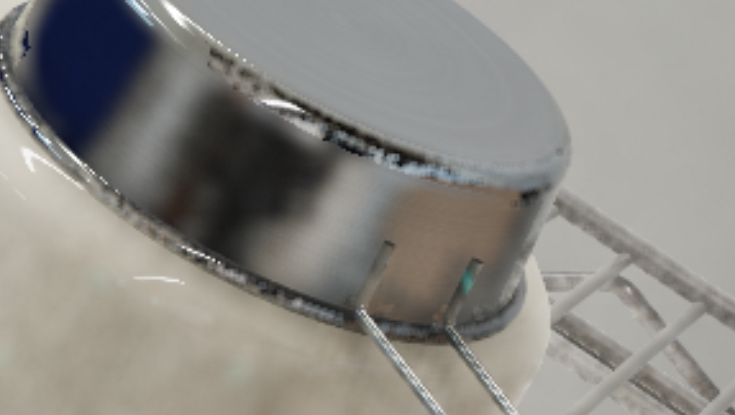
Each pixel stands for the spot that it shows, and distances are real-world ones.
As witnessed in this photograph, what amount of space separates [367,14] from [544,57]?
907 millimetres

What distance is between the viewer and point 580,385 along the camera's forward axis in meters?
1.539

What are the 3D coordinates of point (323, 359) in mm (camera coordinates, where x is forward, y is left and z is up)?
(572, 7, -23)

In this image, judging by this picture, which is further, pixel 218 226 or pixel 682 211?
pixel 682 211

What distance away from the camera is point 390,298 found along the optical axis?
578mm

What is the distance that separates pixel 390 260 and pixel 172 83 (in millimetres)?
43

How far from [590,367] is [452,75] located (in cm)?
24.8

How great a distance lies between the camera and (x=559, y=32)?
1510 millimetres

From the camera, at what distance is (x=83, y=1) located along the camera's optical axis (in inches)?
22.90

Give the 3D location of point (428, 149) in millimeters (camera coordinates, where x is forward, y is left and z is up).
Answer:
(572, -9, 9)

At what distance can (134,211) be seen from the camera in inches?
22.41

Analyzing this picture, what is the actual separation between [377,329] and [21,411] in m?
0.057

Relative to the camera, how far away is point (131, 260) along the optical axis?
56.6cm

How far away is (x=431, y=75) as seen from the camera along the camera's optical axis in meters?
0.601

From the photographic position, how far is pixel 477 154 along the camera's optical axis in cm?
58.0

